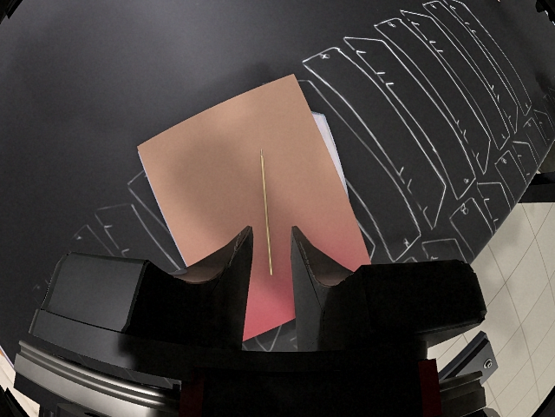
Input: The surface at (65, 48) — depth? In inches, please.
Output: Looks like 9.6 inches.
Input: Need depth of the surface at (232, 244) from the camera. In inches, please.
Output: Around 4.3 inches.
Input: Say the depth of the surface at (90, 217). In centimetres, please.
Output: Around 24.8 centimetres.
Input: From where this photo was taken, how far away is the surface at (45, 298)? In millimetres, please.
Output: Roughly 29 millimetres from the viewpoint.
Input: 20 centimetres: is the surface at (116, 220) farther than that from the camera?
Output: yep
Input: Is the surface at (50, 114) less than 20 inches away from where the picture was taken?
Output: yep
